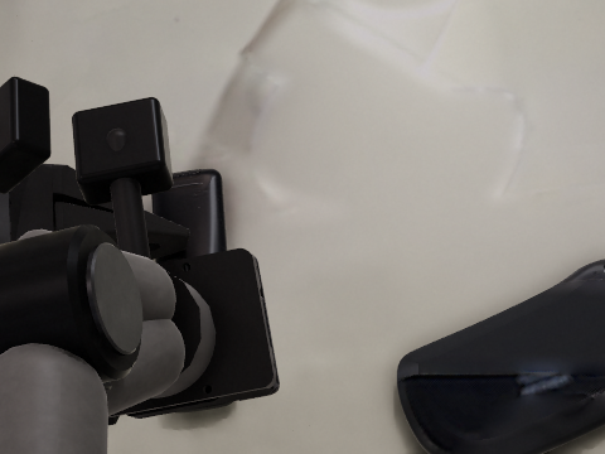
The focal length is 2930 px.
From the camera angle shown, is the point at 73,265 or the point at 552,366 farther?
the point at 552,366

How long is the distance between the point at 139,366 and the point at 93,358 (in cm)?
10.3

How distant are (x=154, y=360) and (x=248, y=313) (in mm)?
84

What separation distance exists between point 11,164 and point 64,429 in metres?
0.294

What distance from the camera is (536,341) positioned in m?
1.448

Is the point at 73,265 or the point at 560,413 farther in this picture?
the point at 560,413

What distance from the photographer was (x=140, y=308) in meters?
1.196

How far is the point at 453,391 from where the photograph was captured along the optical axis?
1.441m

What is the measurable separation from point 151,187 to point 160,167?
0.048 feet

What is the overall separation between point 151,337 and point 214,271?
8.1 cm

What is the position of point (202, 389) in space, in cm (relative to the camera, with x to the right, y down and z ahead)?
(-4.6, 7.4, 133.6)

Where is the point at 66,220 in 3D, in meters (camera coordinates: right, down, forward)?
(-0.118, -0.003, 1.458)

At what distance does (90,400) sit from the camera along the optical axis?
3.755 feet

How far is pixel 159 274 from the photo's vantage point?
1.281 metres

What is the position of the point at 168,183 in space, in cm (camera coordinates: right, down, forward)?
(-6.2, -2.0, 134.3)

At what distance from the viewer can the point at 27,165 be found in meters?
1.399

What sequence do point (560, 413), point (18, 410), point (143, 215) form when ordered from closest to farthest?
point (18, 410), point (143, 215), point (560, 413)

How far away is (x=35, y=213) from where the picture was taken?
145.9 centimetres

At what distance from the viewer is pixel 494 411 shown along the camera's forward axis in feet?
4.697

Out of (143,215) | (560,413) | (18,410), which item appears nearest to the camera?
(18,410)

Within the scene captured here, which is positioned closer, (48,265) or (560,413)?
(48,265)

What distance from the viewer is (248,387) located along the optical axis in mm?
1334

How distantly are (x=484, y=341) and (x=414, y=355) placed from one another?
3.6cm
